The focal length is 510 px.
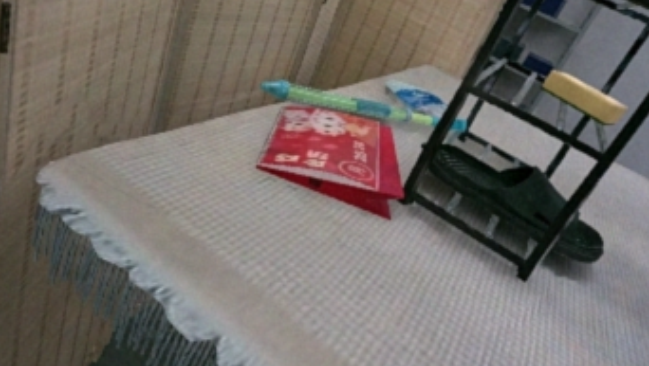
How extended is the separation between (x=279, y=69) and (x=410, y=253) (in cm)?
71.2

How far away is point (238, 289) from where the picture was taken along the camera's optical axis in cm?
43.4

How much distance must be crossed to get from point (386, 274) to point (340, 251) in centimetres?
5.2

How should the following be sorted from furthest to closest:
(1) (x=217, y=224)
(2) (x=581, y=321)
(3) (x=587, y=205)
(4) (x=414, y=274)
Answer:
(3) (x=587, y=205), (2) (x=581, y=321), (4) (x=414, y=274), (1) (x=217, y=224)

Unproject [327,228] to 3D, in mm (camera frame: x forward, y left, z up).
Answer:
(571, -1, -49)

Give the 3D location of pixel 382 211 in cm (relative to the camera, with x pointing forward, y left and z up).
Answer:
(64.4, -6.9, -3.4)

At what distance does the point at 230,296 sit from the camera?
16.65 inches

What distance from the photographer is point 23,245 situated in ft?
1.817

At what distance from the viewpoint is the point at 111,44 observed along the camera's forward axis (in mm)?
588

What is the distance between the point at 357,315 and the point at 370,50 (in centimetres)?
133.1

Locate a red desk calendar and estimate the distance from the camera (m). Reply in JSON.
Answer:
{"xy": [353, 179], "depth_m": 0.621}

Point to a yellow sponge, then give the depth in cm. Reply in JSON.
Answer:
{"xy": [608, 114], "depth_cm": 74.8}

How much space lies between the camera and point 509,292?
2.045 feet

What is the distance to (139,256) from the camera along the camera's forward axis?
16.31 inches

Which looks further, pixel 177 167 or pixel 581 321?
pixel 581 321

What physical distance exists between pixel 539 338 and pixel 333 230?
0.243 m

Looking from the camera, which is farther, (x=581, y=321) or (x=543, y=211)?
(x=543, y=211)

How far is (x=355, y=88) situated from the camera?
3.507ft

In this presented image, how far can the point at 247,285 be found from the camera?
0.443 m
